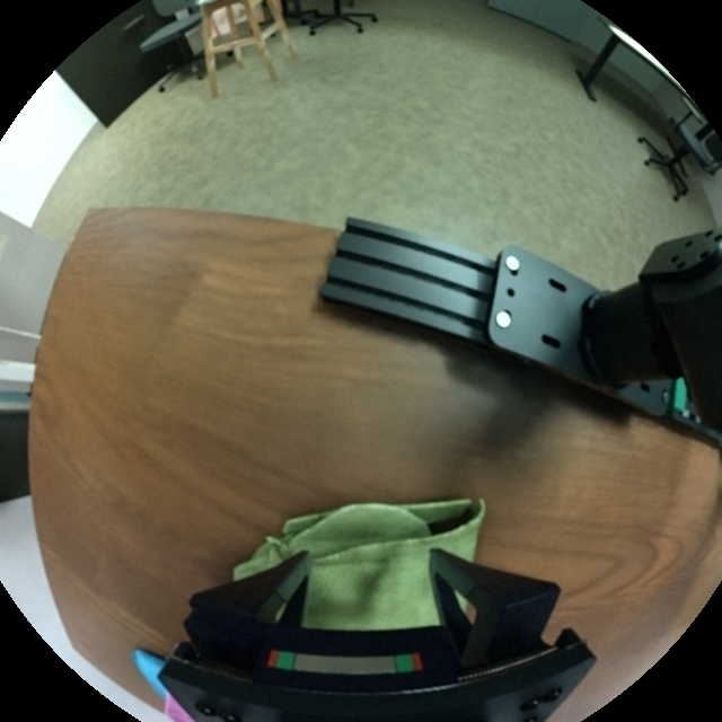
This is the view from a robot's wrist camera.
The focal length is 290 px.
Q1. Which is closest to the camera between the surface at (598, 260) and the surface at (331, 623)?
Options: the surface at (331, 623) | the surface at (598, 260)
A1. the surface at (331, 623)

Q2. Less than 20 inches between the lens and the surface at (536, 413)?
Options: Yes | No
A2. Yes

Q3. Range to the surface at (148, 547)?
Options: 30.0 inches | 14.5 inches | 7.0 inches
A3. 7.0 inches

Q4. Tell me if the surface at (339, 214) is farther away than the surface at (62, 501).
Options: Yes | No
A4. Yes

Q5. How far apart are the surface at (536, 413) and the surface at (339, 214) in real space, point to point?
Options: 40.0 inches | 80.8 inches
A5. 40.0 inches

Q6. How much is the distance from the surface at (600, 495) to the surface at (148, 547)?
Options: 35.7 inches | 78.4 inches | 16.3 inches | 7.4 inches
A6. 16.3 inches

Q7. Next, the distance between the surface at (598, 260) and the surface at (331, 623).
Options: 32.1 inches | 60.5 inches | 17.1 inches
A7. 60.5 inches

